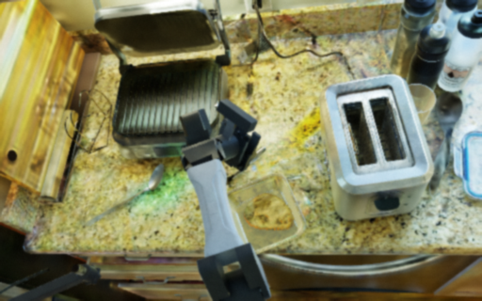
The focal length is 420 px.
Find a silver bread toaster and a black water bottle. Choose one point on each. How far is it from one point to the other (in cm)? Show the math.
Silver bread toaster: at (393, 122), depth ≈ 88.1 cm
Black water bottle: at (427, 72), depth ≈ 97.3 cm
Difference in the image plane ≈ 16.6 cm
Depth difference = 97.3 - 88.1 = 9.2 cm
Distance = sqrt(difference in the image plane^2 + depth difference^2) = sqrt(16.6^2 + 9.2^2) = 19.0 cm
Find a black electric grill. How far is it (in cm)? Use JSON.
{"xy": [128, 35], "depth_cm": 108.2}
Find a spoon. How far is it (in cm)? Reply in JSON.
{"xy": [449, 114], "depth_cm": 103.4}
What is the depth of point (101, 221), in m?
1.081
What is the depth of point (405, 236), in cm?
92.5
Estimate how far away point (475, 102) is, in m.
1.041
